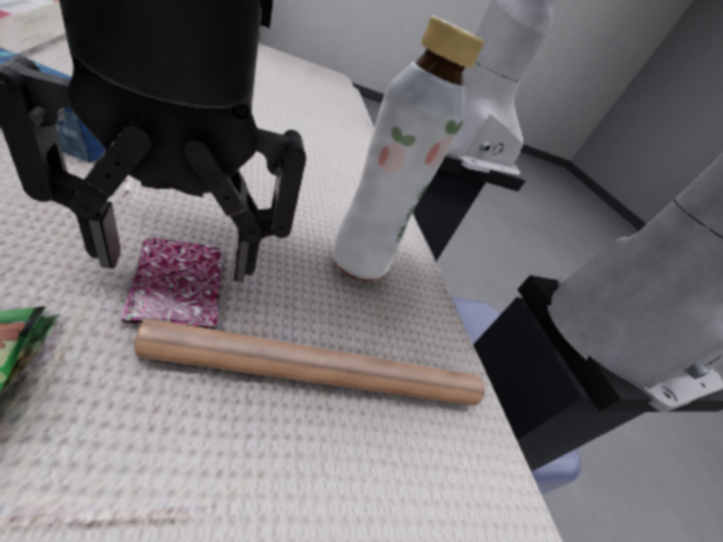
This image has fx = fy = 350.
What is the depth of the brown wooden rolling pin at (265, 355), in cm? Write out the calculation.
Real span ≈ 23.8 cm
Edge pixels: (135, 336), (484, 388)
Span in pixels = √((484 − 135)² + (388 − 336)²) = 353 px
Distance from the camera = focal length × real span ÷ span in pixels = 350 × 23.8 ÷ 353 = 23.6 cm
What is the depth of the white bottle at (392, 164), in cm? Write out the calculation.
Real span ≈ 5.5 cm
Edge pixels: (367, 152), (429, 183)
Span in pixels = √((429 − 367)² + (183 − 152)²) = 69 px
Distance from the camera = focal length × real span ÷ span in pixels = 350 × 5.5 ÷ 69 = 27.9 cm
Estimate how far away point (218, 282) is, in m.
0.272
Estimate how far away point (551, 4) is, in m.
0.553
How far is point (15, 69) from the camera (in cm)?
14.9
